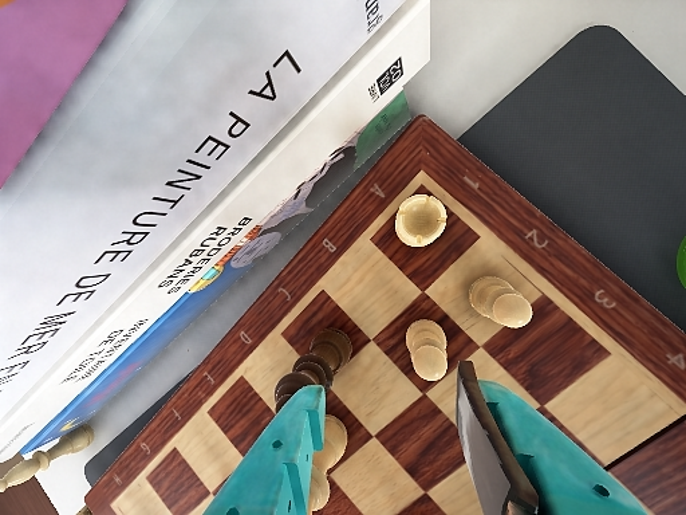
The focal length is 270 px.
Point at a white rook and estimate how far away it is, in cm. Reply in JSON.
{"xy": [413, 221], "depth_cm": 8.1}
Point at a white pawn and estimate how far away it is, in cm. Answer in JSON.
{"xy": [505, 306], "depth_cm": 8.0}
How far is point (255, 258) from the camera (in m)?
0.149
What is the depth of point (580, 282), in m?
0.100
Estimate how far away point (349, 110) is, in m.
0.094
